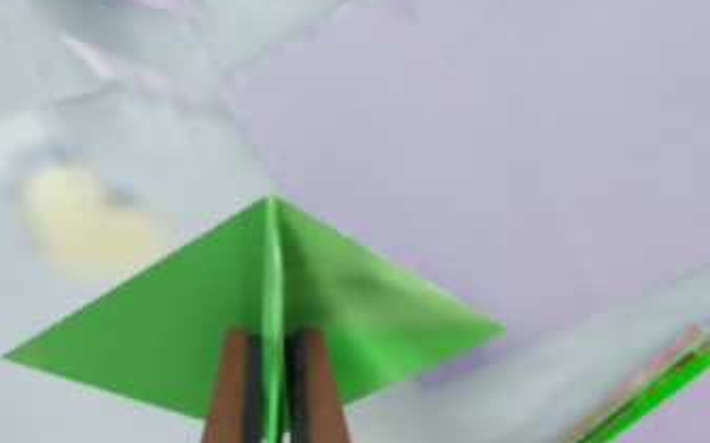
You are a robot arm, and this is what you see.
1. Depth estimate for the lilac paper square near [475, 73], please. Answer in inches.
~9 inches
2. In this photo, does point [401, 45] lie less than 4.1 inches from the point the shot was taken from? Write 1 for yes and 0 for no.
0
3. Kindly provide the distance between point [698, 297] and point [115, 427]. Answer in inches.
~9 inches
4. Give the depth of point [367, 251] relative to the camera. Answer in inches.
~6 inches
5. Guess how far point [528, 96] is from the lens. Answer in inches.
~9 inches
